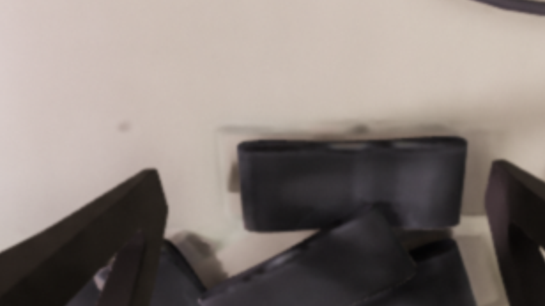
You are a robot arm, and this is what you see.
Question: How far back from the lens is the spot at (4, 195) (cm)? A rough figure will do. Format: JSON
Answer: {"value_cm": 14}

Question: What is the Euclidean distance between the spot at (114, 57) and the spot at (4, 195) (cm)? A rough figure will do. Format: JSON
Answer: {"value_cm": 5}

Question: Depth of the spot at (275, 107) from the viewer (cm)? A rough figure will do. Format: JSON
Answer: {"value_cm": 12}

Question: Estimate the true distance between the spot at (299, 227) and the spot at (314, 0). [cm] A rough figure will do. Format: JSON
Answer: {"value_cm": 6}

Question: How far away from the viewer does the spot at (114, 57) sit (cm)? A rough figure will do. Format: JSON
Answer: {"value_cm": 12}

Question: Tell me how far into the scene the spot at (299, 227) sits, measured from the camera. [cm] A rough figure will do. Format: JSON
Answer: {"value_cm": 13}

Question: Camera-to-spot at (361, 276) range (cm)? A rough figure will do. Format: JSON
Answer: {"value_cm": 13}

